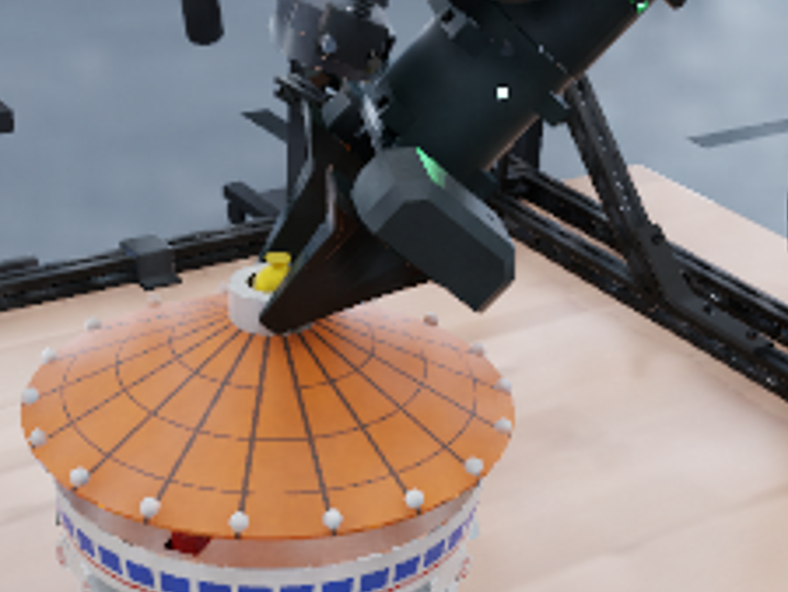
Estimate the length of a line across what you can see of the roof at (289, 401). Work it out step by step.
Physical size ≈ 20.5 cm
Endpoints: (21, 401), (514, 401)
Size in pixels = 514 − 21 = 493 px
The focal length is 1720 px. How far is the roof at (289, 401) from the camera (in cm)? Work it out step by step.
Distance from the camera = focal length × physical size / size in pixels = 1720 × 20.5 / 493 = 71.5 cm
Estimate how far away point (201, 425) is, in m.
0.669
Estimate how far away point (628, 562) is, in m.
0.926
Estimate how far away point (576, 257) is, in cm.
124.7
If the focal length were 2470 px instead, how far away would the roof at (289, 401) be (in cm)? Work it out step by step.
Distance from the camera = focal length × physical size / size in pixels = 2470 × 20.5 / 493 = 102.7 cm
